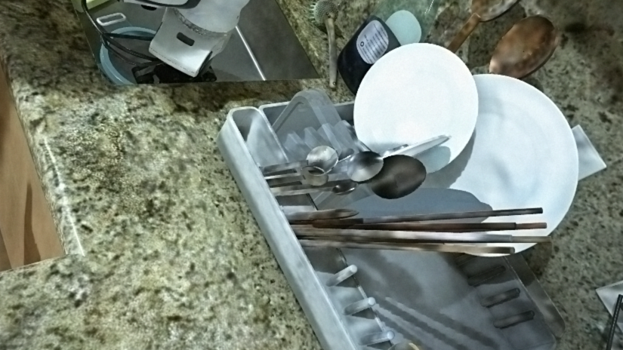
[request] Depth reading at point (526, 265) in centimeters? A rough figure will do.
[reply] From the lens, point (526, 265) is about 68 cm away.
[request] what is distance of point (434, 306) to the camera
Report lengths in centimeters. A rough figure will do.
[reply] The estimated depth of point (434, 306) from the camera is 63 cm.
[request] Which has more distance from the camera: point (12, 249) or point (453, 277)?
[reply] Between point (453, 277) and point (12, 249), the more distant from the lens is point (12, 249).
